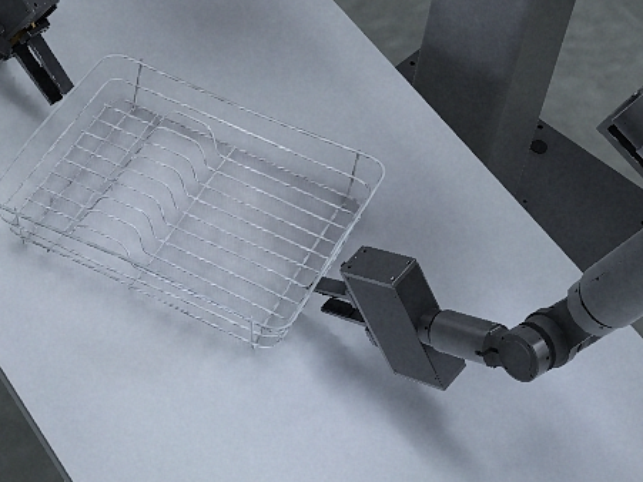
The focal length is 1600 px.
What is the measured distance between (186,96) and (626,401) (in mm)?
710

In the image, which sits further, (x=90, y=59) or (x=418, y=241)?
(x=90, y=59)

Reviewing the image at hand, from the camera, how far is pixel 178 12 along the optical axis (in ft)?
7.40

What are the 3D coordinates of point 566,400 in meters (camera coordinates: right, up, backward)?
(0.292, -0.189, -1.914)

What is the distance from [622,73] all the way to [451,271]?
1.49 meters

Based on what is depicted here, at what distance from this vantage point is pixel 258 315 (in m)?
1.94

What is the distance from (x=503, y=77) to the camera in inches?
85.56

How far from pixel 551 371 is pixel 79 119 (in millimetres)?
699

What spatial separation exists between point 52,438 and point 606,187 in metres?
1.15

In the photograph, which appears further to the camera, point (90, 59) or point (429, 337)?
point (90, 59)

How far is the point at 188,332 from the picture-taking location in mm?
1914

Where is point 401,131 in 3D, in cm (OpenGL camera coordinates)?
(10.8, 14.7, -215.8)

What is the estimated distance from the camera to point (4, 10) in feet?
6.54

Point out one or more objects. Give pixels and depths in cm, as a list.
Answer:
- white wire dish rack [310,290]: 185.2 cm

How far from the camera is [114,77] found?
85.16 inches

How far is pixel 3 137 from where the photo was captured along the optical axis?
207.4 centimetres

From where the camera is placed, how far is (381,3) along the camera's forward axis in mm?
3433

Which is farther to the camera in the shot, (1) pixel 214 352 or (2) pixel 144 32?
(2) pixel 144 32
